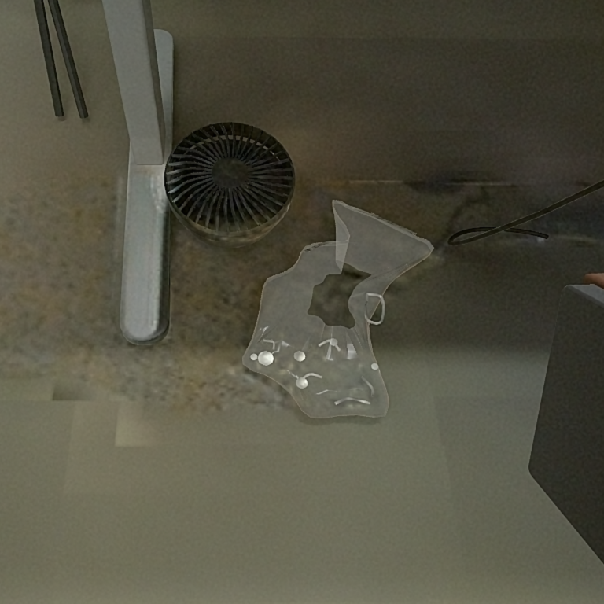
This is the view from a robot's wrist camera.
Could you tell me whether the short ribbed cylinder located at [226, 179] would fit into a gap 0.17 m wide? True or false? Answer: false
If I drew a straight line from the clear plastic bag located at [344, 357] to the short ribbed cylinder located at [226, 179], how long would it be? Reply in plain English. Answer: The Euclidean distance from the clear plastic bag located at [344, 357] to the short ribbed cylinder located at [226, 179] measures 0.326 m.
